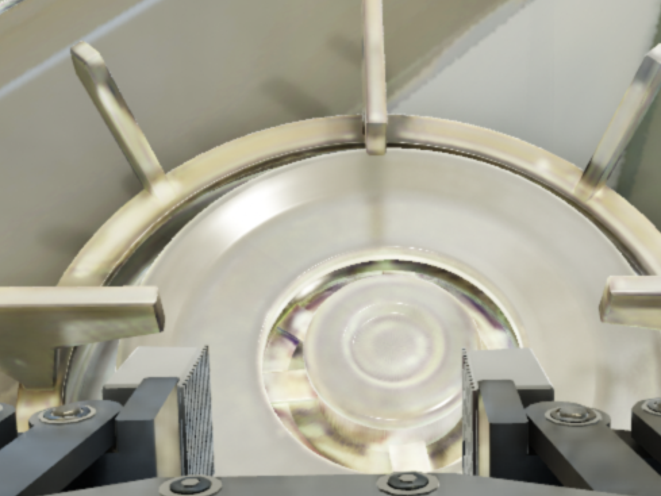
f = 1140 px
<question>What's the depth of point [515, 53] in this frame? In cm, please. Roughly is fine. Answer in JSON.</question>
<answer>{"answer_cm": 40}</answer>
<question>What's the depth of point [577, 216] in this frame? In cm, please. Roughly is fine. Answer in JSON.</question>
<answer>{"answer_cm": 30}</answer>
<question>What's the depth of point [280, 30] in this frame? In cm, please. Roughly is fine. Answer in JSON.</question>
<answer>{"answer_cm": 41}</answer>
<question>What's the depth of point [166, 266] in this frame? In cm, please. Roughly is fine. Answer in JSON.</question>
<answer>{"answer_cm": 29}</answer>
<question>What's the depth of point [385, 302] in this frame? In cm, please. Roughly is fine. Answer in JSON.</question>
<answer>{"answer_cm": 28}</answer>
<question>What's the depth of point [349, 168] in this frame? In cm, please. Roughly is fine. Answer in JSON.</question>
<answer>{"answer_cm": 31}</answer>
